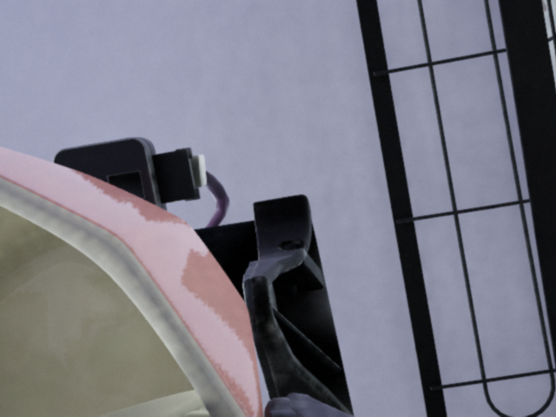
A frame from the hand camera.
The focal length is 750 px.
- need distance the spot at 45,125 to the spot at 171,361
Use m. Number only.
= 0.545
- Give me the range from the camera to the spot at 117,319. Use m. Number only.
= 0.159
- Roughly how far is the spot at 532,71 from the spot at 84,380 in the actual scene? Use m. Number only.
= 0.190
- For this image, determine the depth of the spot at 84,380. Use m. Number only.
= 0.159
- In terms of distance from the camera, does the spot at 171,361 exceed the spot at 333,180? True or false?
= False
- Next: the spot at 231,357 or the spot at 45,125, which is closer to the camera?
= spot at 231,357
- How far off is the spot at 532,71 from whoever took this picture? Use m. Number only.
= 0.267
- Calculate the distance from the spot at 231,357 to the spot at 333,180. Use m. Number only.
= 0.602
